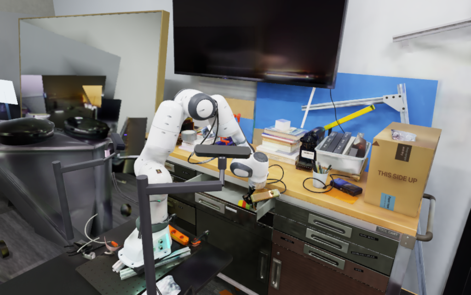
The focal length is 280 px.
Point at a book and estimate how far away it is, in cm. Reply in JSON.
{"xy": [267, 136], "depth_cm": 183.4}
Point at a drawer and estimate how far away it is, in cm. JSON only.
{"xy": [295, 243], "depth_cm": 147.9}
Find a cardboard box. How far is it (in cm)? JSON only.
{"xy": [392, 160], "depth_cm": 121.2}
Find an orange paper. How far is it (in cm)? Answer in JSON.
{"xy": [345, 196], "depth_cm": 137.5}
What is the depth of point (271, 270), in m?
1.629
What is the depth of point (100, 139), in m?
2.269
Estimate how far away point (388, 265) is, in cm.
122.6
